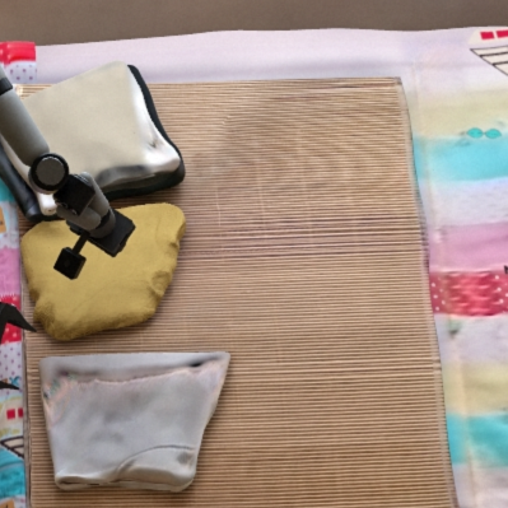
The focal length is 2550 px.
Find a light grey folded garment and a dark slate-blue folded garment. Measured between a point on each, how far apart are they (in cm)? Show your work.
Light grey folded garment: pixel (111, 416), depth ≈ 436.0 cm
Dark slate-blue folded garment: pixel (27, 205), depth ≈ 454.9 cm
Gap in the image plane ≈ 40.5 cm
Depth gap = 454.9 − 436.0 = 18.9 cm
Straight-line distance = √(gap in the image plane² + depth gap²) = √(40.5² + 18.9²) = 44.7 cm
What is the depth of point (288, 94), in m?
4.74
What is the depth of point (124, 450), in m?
4.32
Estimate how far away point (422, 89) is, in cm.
474.9
